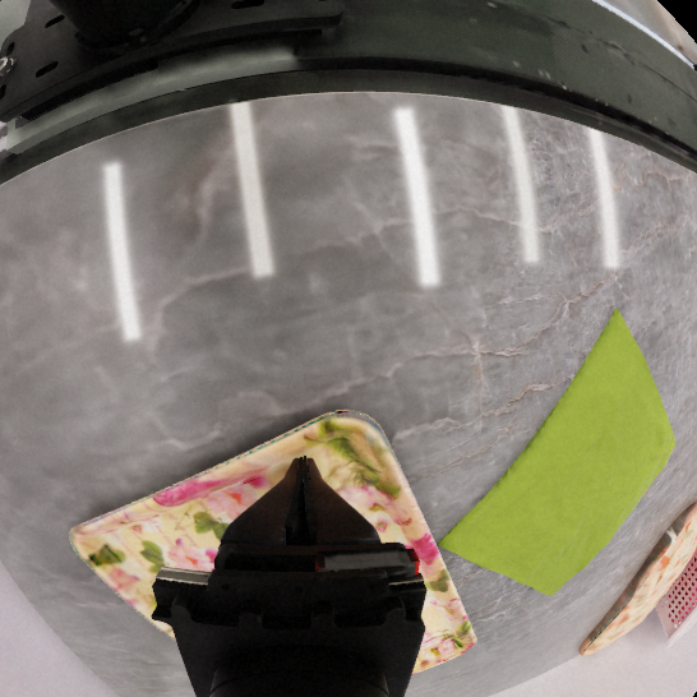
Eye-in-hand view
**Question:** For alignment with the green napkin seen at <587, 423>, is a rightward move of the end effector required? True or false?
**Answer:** True.

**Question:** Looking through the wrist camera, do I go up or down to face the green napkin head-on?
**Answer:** Should be up.

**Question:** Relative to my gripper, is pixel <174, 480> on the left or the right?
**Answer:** Hmm, left.

